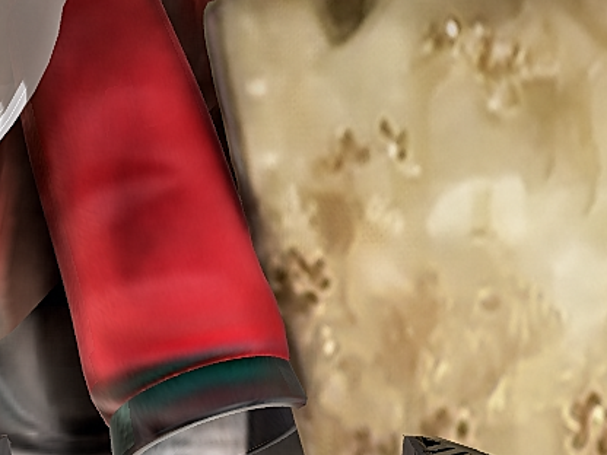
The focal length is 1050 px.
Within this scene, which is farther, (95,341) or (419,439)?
(95,341)

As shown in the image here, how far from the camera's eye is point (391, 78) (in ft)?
0.83

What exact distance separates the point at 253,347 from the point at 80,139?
62 mm

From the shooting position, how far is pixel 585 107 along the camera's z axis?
26.2 cm

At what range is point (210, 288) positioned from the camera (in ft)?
0.71

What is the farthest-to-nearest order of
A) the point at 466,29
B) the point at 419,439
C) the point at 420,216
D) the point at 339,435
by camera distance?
the point at 466,29, the point at 420,216, the point at 339,435, the point at 419,439

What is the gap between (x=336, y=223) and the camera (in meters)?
0.23

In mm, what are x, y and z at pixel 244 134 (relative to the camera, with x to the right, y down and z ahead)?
(-14, -22, 242)

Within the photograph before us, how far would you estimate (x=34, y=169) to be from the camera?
247 millimetres

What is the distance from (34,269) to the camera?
9.64 inches

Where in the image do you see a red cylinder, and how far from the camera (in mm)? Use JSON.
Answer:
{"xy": [132, 174], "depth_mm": 228}

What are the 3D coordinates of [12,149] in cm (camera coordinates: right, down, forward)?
(-7.1, -1.9, 25.2)

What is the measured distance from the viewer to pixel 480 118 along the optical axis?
252mm

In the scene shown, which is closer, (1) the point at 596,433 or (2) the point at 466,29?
(1) the point at 596,433

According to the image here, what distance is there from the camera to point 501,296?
238mm

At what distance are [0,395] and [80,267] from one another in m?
0.04

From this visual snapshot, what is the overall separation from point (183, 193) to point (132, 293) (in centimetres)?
2.6

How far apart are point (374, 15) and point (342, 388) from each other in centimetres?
9.8
